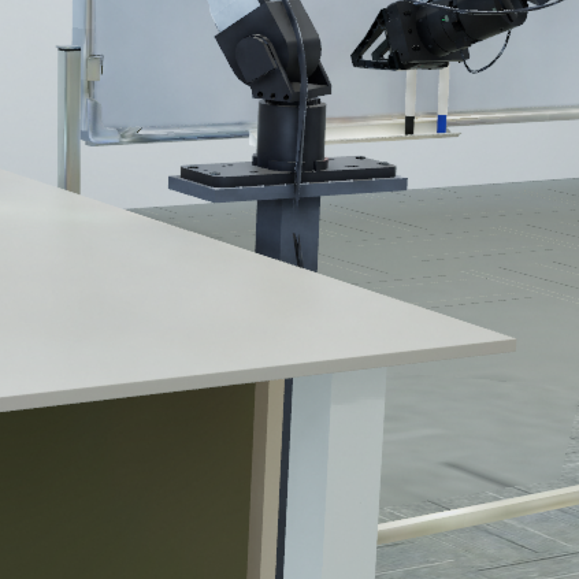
Prompt: Pixel (245,78) is how far from the camera (meters)?
Response: 2.26

Prompt: Can you see whether pixel (293,67) or pixel (500,112) is farther from the camera?
Response: pixel (500,112)

Prompt: Is pixel (259,49) farther from the camera than the whiteboard marker tray at (368,133), or is it the other way around?
Response: whiteboard marker tray at (368,133)

Prompt: What is the distance between the camera and pixel (370,171) (meters)?
Response: 2.32

Prompt: camera to pixel (420,74) distance pls
I need it in meters.
Response: 2.85

Prompt: Depth of pixel (378,48) from the viewer (meters)?
Response: 2.70

